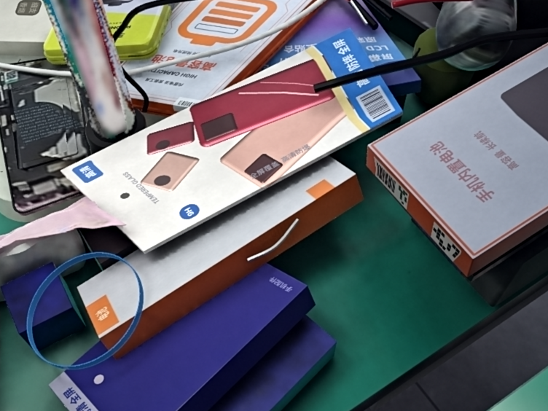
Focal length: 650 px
The distance from the camera to the point at (47, 76) is 0.515 meters.
The microscope stand pole @ (87, 14) lies at roughly 0.369 meters from the camera.
From the lens, the screen protector box @ (260, 138) is about 0.437 meters away.
The distance between the camera and the point at (358, 119) comes out to 0.435 meters.
